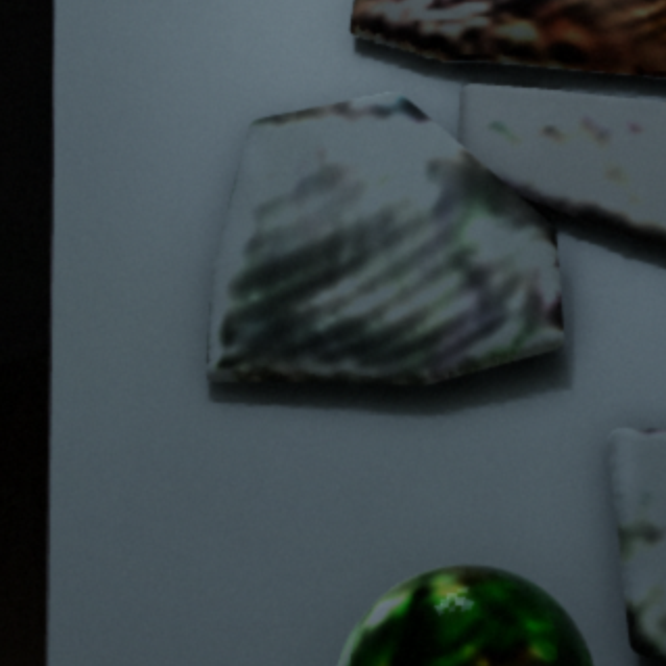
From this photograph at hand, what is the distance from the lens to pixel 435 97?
0.621m

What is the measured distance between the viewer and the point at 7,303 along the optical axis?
5.107ft

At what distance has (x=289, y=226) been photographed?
0.575 meters

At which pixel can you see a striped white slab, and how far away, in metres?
(437, 287), 0.542 metres

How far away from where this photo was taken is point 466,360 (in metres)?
0.524

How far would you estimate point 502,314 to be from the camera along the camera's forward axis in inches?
20.88

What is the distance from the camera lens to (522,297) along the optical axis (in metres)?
0.533

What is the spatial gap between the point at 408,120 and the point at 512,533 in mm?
171

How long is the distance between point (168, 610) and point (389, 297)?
121 millimetres

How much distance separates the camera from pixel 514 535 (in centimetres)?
48.8

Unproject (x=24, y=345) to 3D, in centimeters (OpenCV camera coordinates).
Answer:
(-27.8, 1.1, 159.6)

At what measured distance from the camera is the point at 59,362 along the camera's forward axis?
0.568 meters

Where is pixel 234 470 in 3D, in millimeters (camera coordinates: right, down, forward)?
(-29, 41, 523)

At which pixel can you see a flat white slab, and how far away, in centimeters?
(629, 157), 57.3 centimeters

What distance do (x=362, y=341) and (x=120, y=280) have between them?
0.321ft
